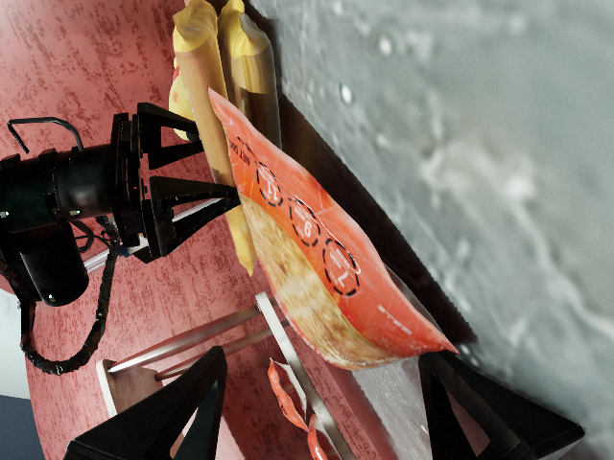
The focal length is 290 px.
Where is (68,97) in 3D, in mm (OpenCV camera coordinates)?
(-462, -257, 395)

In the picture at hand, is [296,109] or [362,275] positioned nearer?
[362,275]

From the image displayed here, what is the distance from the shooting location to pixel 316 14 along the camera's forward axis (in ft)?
0.279

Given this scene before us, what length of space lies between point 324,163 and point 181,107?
304mm

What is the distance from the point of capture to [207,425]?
3.68 inches

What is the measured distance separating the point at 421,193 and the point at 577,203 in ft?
0.159

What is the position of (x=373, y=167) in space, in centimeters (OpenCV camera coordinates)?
(2.4, -2.3, 10.2)

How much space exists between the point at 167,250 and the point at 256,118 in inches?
4.76

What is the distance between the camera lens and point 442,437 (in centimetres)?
8.7

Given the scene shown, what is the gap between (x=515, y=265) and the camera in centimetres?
5.7

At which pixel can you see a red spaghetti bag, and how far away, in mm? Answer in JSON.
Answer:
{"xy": [279, 379], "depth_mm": 286}

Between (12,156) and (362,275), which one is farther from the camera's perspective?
(12,156)

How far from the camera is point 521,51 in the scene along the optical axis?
0.113 ft

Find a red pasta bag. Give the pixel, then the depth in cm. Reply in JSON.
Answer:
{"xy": [341, 323], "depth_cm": 12.8}

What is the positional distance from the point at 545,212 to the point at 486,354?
57 millimetres

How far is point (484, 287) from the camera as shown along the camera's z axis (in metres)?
0.071

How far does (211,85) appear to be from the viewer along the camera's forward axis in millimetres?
143

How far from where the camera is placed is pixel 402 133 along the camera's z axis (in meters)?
0.078
